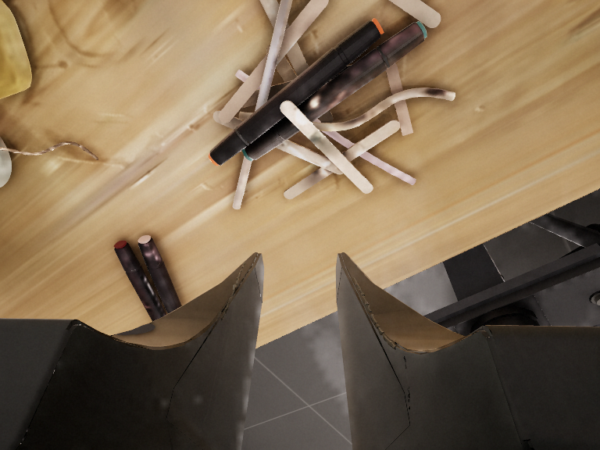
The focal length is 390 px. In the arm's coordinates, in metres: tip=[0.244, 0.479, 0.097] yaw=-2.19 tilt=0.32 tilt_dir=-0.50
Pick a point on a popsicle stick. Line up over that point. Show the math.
Popsicle stick: pixel (300, 58)
Spot straight below the gripper: (314, 114)
Gap right in the image ≈ -0.011 m
Gap up in the image ≈ 0.034 m
Image right, in the arm's axes = (cos(yaw), sin(yaw)) = (cos(-2.19), sin(-2.19)) = (-0.580, -0.814)
Image up, in the arm's axes = (-sin(yaw), cos(yaw)) = (0.814, -0.580)
Move = gap right * image right + gap up * image up = -0.011 * (-0.580, -0.814) + 0.034 * (0.814, -0.580) = (0.034, -0.011) m
New position = tip + move = (0.244, 0.479) + (0.034, -0.011) = (0.278, 0.468) m
Length of the move = sqrt(0.034^2 + (-0.011)^2) = 0.036 m
Lined up to begin with (within 0.02 m)? 0.036 >= 0.02, so no
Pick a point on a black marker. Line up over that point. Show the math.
Black marker: pixel (159, 275)
Spot straight below the gripper: (314, 114)
Gap right in the image ≈ -0.151 m
Gap up in the image ≈ -0.165 m
Image right, in the arm's axes = (cos(yaw), sin(yaw)) = (cos(-2.19), sin(-2.19)) = (-0.580, -0.814)
Image up, in the arm's axes = (-sin(yaw), cos(yaw)) = (0.814, -0.580)
Move = gap right * image right + gap up * image up = -0.151 * (-0.580, -0.814) + (-0.165) * (0.814, -0.580) = (-0.047, 0.219) m
New position = tip + move = (0.244, 0.479) + (-0.047, 0.219) = (0.197, 0.698) m
Length of the move = sqrt((-0.047)^2 + 0.219^2) = 0.224 m
Lined up to begin with (within 0.02 m)? 0.224 >= 0.02, so no
